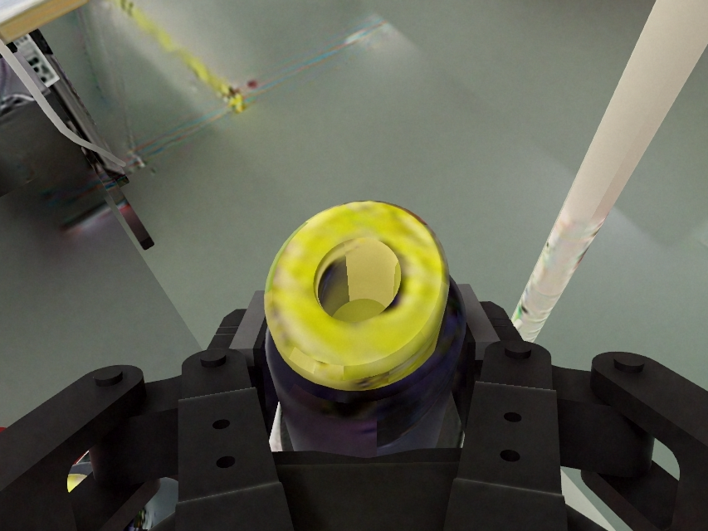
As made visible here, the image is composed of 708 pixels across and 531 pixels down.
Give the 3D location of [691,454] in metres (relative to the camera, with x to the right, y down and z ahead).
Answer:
(0.049, 0.027, 0.088)

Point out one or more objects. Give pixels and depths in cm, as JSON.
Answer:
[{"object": "yellow topped thread spool", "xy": [373, 284], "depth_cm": 12.8}]

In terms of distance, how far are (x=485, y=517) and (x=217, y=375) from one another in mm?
61

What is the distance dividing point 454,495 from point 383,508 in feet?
0.046

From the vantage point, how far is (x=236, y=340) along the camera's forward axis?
0.411ft

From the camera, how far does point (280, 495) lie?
0.219 ft

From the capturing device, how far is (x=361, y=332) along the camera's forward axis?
0.341 ft

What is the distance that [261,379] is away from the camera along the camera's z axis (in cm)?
12.4

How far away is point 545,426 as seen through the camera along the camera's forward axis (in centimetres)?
8.2

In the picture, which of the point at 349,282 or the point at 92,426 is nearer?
the point at 92,426

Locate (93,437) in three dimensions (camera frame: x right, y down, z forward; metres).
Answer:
(-0.043, 0.028, 0.097)

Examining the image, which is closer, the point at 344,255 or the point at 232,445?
the point at 232,445

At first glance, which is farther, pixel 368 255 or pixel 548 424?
pixel 368 255

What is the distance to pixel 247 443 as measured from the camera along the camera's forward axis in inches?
3.17

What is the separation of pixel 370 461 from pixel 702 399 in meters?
0.054

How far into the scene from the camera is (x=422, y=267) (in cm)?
11.0

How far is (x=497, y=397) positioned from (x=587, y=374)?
0.034 metres

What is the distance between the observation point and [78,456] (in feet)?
0.308
